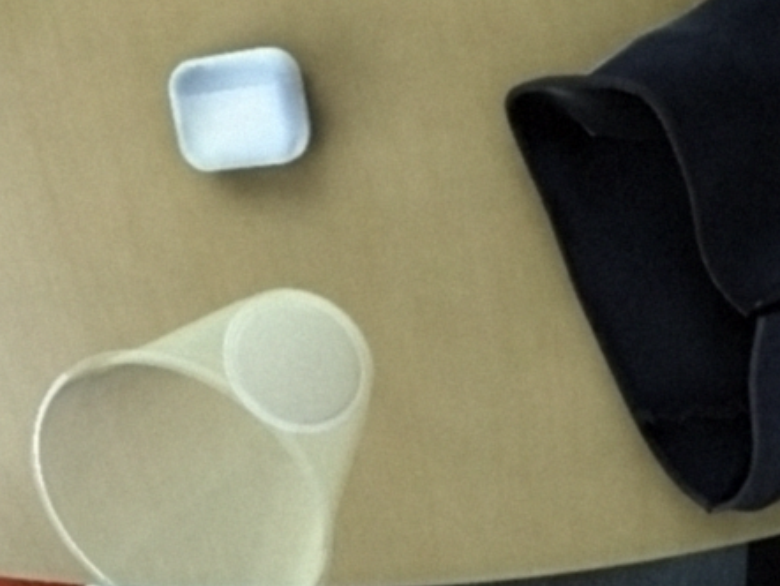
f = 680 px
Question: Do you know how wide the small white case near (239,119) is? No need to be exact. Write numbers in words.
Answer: Five centimetres

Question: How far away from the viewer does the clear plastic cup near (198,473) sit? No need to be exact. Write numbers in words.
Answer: Twenty-five centimetres

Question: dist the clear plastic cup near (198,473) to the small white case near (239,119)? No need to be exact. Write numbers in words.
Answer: Thirteen centimetres

